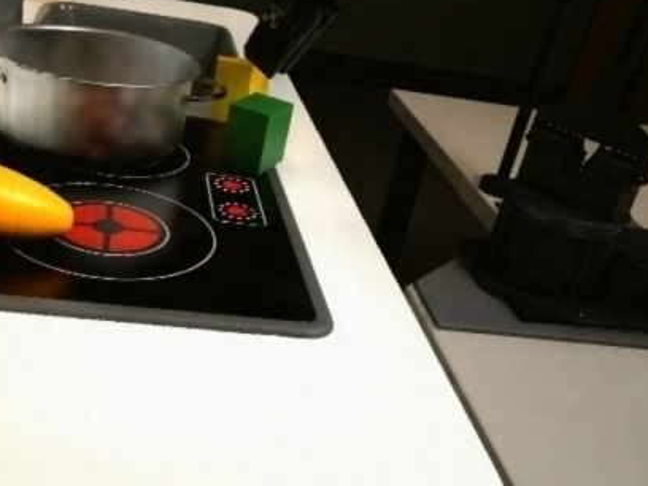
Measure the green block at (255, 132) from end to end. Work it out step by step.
True size ~ 5.0 cm
Edges: (247, 172), (263, 95)
Size in pixels = sqrt((263 - 247)**2 + (172 - 95)**2) = 79 px
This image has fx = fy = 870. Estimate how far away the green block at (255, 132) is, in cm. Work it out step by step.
Distance from the camera = focal length * true size / size in pixels = 870 * 5.0 / 79 = 55.1 cm
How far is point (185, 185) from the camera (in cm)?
49.0
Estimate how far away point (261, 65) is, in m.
0.511
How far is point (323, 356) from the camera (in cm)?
36.3
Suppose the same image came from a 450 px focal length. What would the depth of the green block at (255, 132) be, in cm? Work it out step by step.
Distance from the camera = focal length * true size / size in pixels = 450 * 5.0 / 79 = 28.5 cm
